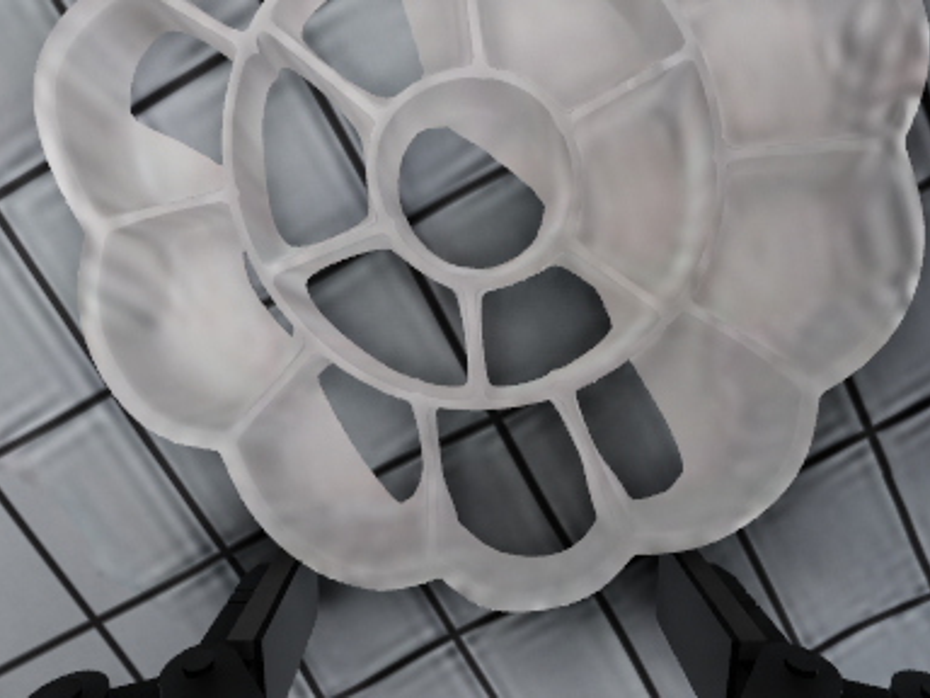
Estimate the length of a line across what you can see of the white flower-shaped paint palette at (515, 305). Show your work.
True span ~ 17.6 cm
Endpoints: (77, 305), (908, 305)
Span in pixels = 908 - 77 = 831 px
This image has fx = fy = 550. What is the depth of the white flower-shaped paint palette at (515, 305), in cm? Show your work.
Distance from the camera = focal length * true span / span in pixels = 550 * 17.6 / 831 = 11.6 cm
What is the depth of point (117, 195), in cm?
11.8
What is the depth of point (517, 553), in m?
0.136
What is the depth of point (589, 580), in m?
0.127
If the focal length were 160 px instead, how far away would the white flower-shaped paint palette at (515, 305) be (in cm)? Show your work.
Distance from the camera = focal length * true span / span in pixels = 160 * 17.6 / 831 = 3.4 cm
